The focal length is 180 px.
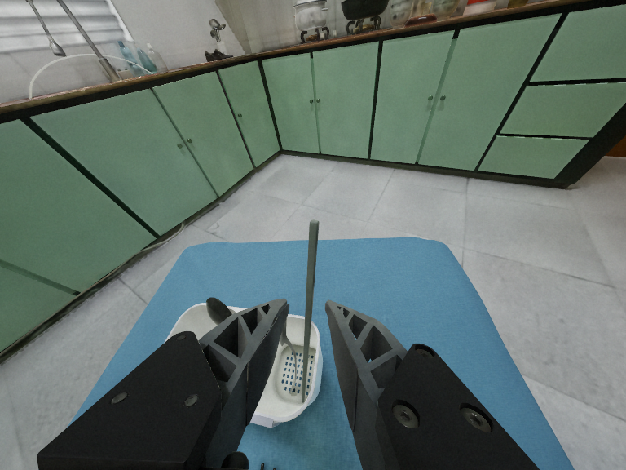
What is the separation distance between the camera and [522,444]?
0.640 feet

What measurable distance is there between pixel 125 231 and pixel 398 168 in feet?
6.412

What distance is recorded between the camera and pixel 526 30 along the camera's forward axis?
0.821 meters

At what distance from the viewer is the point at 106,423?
3.5 centimetres

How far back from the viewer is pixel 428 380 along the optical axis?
0.048 meters

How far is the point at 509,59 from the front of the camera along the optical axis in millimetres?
893

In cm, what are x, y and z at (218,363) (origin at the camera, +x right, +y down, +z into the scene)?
(-3.3, 4.5, 6.3)

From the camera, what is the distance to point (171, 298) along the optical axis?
36.3cm

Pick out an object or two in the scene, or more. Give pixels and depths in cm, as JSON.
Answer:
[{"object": "grey chopstick", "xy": [311, 232], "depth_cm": 13.9}, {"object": "white pot", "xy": [307, 20], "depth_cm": 130.1}]

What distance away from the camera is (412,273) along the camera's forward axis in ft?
1.112

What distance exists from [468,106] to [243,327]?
62.36 inches

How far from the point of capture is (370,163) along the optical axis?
1621mm

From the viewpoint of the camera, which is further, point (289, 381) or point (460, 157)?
point (460, 157)

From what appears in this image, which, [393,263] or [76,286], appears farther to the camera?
[76,286]

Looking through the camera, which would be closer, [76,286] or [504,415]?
[504,415]

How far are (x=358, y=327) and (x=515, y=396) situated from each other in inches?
11.63

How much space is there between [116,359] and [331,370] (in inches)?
13.90

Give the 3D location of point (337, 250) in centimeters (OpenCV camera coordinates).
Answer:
(5.4, 3.3, 39.3)
